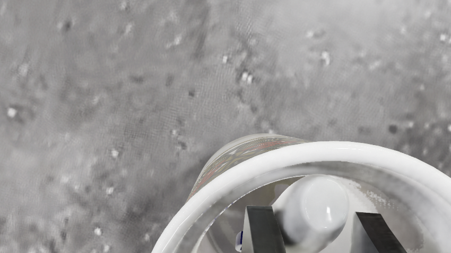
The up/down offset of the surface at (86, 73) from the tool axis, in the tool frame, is 2.6 cm up.
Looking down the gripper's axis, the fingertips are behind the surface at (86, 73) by 11.8 cm.
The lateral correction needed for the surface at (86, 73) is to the left.
